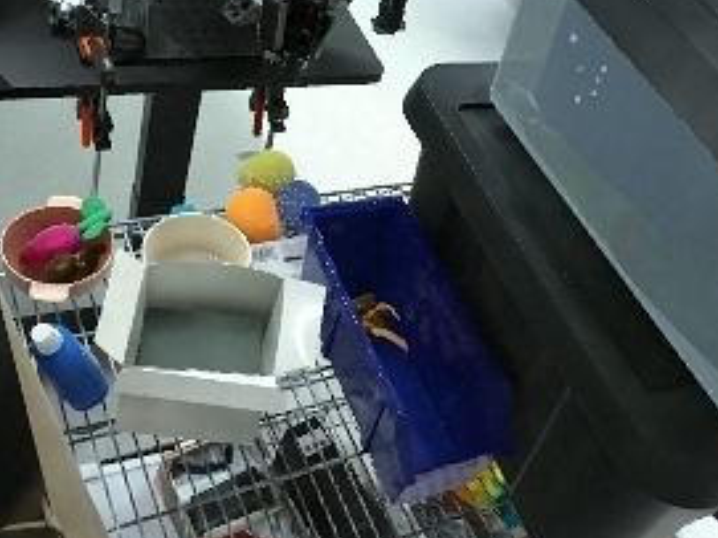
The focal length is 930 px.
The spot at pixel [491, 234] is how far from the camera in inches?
about 36.0 inches
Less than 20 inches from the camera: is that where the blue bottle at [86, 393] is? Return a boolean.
false
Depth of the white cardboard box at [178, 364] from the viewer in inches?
about 38.3 inches
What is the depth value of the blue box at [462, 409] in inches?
about 41.0 inches
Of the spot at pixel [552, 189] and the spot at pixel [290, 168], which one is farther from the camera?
the spot at pixel [290, 168]
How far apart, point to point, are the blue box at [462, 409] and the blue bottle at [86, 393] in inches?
about 15.6 inches
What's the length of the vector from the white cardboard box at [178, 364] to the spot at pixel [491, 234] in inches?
about 13.6 inches
